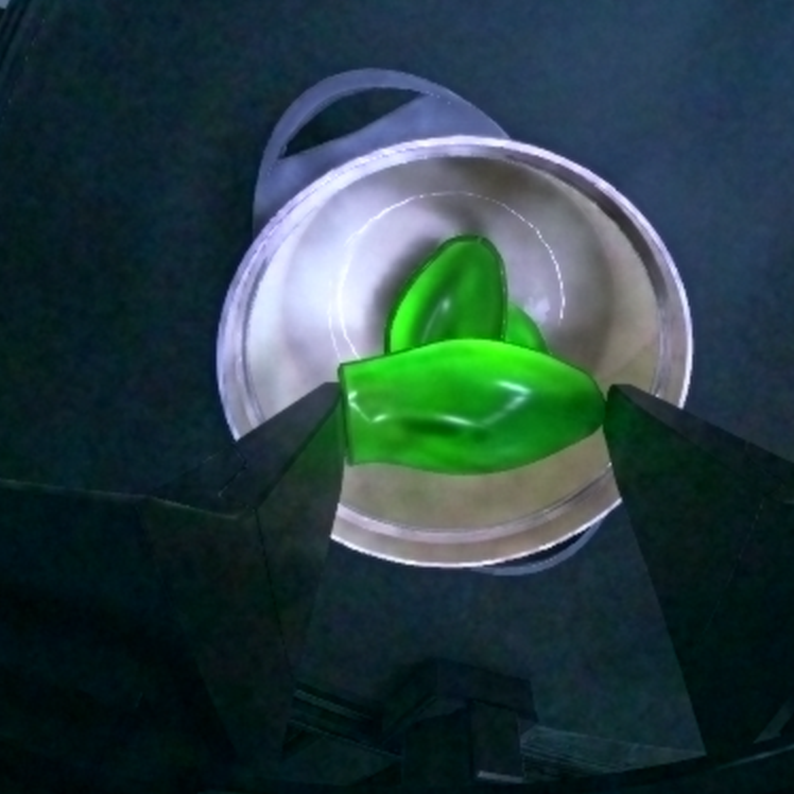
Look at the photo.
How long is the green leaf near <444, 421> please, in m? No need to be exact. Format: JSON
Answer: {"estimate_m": 0.05}
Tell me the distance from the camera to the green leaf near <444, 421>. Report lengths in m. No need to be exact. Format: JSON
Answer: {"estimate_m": 0.11}
